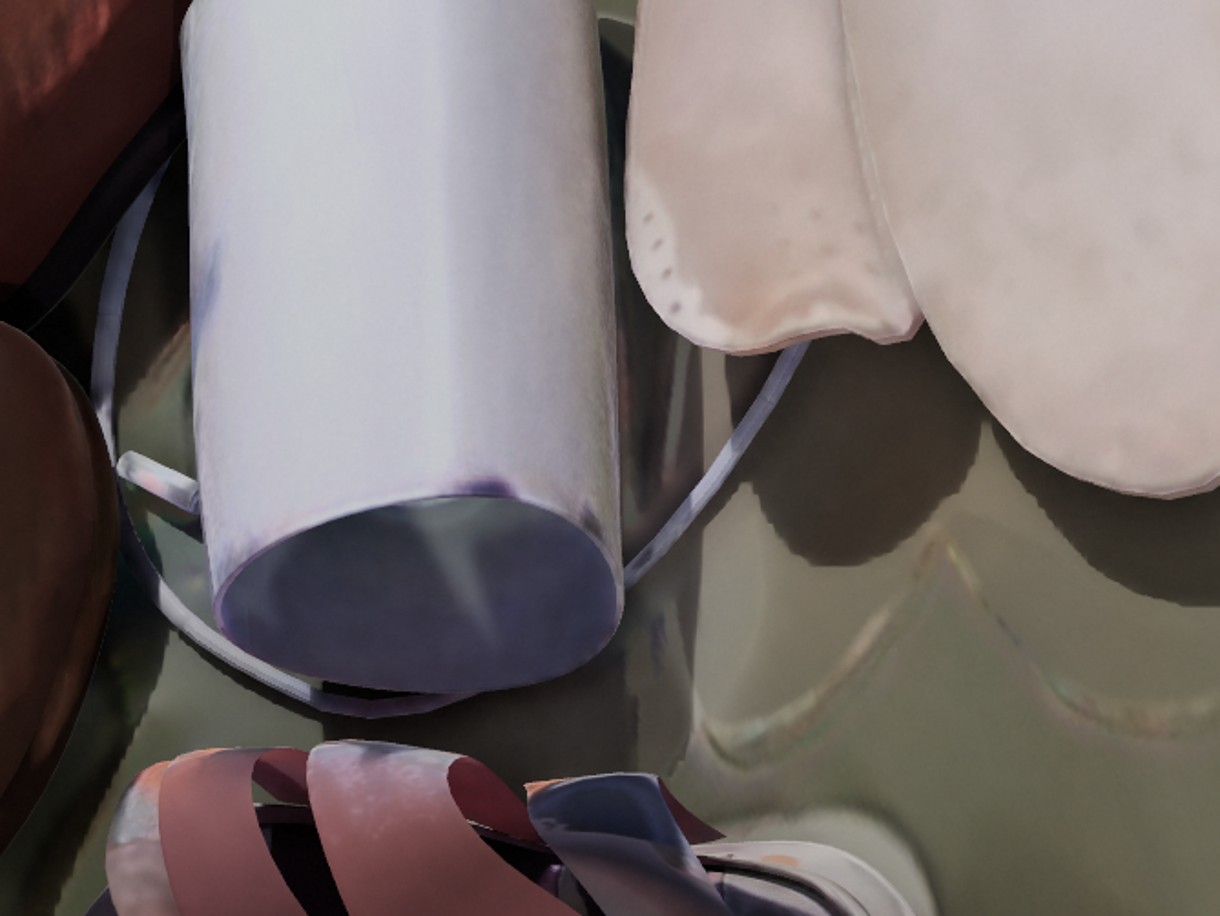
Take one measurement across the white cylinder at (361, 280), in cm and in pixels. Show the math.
Real size ≈ 7.5 cm
Opposite edges: (190, 287), (612, 272)
Size in pixels = √((612 - 190)² + (287 - 272)²) = 422 px
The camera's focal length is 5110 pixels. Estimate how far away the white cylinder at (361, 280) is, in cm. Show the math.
Distance = focal length × real size / size in pixels = 5110 × 7.5 / 422 = 90.8 cm
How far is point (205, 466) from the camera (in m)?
0.887
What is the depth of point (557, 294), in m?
0.879
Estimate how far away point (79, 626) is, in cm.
93.3
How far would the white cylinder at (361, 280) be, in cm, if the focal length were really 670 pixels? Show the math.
Distance = focal length × real size / size in pixels = 670 × 7.5 / 422 = 11.9 cm
